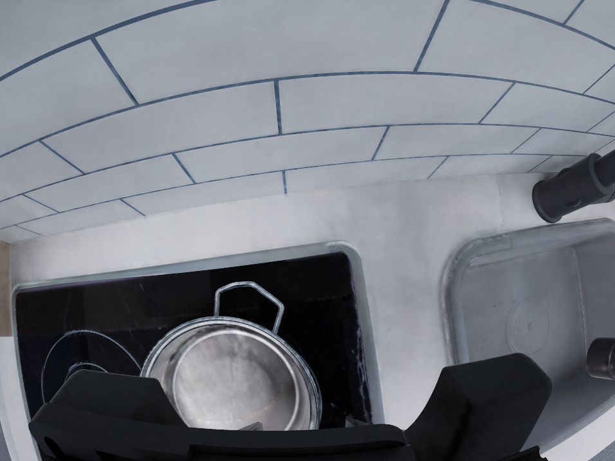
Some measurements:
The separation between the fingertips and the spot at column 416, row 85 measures 0.163 metres.
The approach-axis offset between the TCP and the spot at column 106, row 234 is 0.088 metres.
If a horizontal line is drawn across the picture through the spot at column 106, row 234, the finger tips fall below it.
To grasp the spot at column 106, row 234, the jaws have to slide left.
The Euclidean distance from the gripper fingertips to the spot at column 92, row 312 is 0.158 metres.
